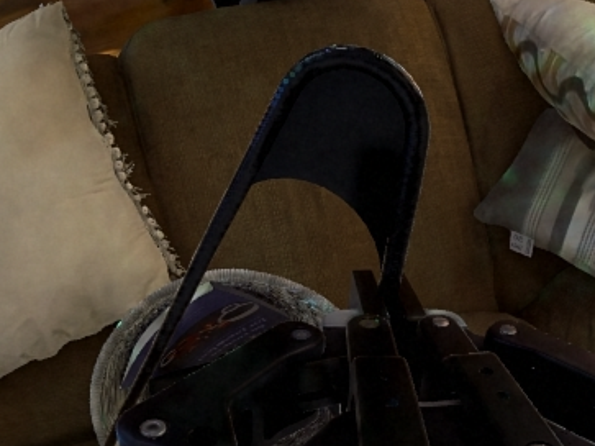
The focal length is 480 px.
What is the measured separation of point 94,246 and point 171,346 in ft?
0.519

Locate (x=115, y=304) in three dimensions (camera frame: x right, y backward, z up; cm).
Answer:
(-23.3, -57.9, -10.6)

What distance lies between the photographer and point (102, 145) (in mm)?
588

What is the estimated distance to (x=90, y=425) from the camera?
0.614 metres

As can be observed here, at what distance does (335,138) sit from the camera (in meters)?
0.132

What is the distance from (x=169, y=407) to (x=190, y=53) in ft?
2.235

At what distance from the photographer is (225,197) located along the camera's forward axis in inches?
5.97

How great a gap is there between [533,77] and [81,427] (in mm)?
913

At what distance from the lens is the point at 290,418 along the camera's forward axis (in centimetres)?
11.7

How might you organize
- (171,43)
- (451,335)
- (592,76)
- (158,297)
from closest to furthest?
(451,335) → (158,297) → (592,76) → (171,43)

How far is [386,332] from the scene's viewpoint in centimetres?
11.9

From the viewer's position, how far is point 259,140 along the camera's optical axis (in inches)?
5.42

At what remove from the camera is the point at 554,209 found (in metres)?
0.645

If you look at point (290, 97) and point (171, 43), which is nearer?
point (290, 97)

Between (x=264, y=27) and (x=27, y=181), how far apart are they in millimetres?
426

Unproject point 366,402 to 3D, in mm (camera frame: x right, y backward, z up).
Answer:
(13, -85, -34)

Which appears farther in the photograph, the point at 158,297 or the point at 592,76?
the point at 592,76
